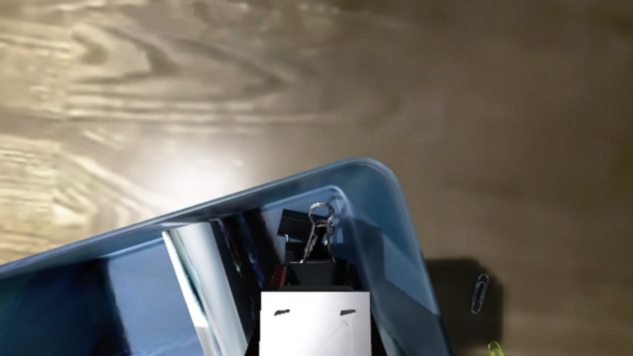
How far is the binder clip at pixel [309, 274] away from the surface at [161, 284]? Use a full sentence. Between the binder clip at pixel [309, 274] and the surface at [161, 284], the distance is 4.4 in.
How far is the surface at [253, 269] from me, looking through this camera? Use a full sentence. The image puts the surface at [253, 269] at a depth of 8.3 in.
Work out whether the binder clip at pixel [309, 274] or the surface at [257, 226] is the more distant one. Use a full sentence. Comparing the surface at [257, 226] and the binder clip at pixel [309, 274], the more distant object is the surface at [257, 226].
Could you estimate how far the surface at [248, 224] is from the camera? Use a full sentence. The camera depth at the surface at [248, 224] is 8.4 in.
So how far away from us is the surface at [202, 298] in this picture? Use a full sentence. From the lens, the surface at [202, 298] is about 5.0 in away.
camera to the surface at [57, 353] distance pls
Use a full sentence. The surface at [57, 353] is at a depth of 6.6 in.
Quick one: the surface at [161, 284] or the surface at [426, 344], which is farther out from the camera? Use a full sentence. Comparing how far the surface at [426, 344] and the surface at [161, 284] are from the camera, the farther is the surface at [161, 284].
